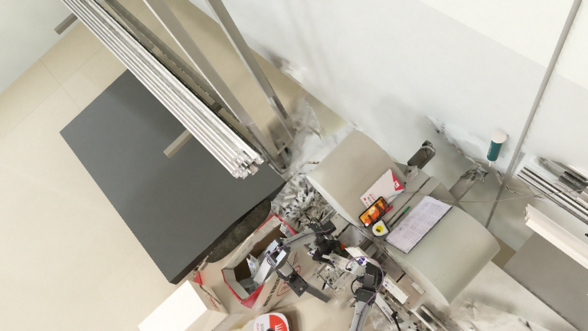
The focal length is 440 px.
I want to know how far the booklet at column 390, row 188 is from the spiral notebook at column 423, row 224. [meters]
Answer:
Approximately 0.26 meters
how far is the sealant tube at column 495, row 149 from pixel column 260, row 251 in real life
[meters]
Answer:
Approximately 1.86 meters
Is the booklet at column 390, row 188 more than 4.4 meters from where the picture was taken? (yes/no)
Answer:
No
